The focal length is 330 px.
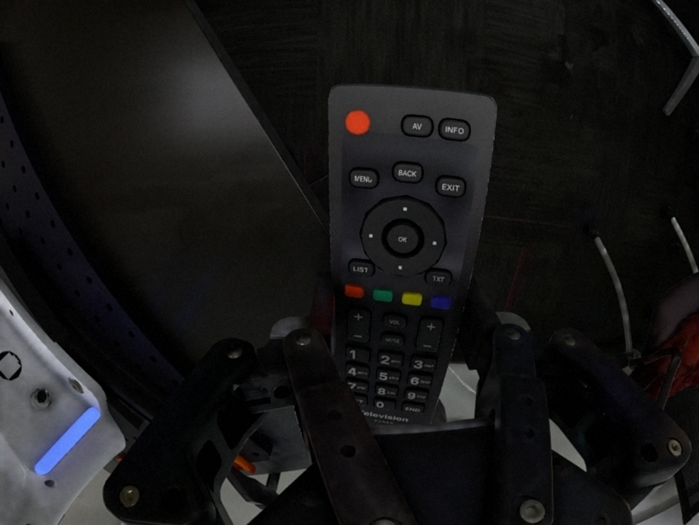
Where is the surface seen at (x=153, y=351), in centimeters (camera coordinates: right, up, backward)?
(-14.5, -6.6, -20.9)

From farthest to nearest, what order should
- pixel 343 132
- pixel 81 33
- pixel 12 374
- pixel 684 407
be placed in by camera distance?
pixel 684 407, pixel 12 374, pixel 81 33, pixel 343 132

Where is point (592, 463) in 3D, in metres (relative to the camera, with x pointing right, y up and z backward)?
(0.071, -0.059, -0.065)

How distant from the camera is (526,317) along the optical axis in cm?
117.4

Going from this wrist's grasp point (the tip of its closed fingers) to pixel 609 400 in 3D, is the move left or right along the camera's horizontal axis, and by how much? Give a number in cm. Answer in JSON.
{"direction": "right", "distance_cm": 5.2}

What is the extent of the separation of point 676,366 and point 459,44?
105.1cm

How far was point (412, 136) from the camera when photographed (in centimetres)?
9.2

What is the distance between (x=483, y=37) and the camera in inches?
29.95

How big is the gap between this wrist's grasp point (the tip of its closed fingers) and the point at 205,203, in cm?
11.2

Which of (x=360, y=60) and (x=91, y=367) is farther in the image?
(x=360, y=60)

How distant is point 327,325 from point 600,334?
1.623 meters

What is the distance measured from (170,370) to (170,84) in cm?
19.6

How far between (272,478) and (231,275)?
252mm

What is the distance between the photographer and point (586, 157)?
88.0 cm

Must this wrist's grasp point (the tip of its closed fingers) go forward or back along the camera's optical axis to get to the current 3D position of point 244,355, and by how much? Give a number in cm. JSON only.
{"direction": "back", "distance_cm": 5.5}

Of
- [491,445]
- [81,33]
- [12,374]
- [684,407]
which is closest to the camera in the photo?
[491,445]

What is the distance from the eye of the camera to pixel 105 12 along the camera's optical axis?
4.62 inches

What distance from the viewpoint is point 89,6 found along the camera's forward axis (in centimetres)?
11.4

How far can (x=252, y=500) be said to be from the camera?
0.828 feet

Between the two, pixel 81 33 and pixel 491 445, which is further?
pixel 81 33

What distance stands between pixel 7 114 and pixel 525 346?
334mm

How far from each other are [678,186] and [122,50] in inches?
65.34

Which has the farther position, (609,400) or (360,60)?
(360,60)

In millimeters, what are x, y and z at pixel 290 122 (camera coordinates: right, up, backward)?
(-178, 422, -929)

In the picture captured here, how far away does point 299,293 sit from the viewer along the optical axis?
0.190 m

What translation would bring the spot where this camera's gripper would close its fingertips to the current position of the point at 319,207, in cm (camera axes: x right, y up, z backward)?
(-3.5, 4.1, -3.8)

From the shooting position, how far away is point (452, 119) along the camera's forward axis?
86 millimetres
